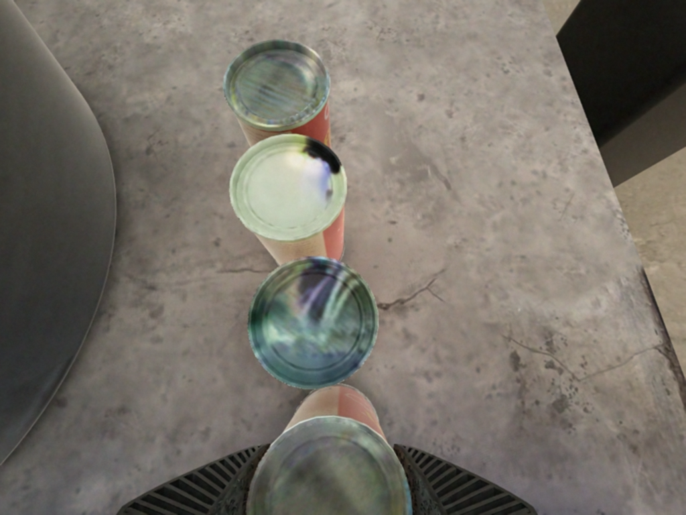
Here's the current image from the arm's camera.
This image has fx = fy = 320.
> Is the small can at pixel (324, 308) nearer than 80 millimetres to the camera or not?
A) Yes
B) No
B
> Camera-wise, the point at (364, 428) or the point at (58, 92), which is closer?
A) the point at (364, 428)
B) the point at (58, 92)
A
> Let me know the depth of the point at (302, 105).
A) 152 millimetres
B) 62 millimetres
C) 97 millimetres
A
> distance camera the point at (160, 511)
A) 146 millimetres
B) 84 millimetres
B
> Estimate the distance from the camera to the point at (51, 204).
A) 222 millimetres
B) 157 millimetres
B
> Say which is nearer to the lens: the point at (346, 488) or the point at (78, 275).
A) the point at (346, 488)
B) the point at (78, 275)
A
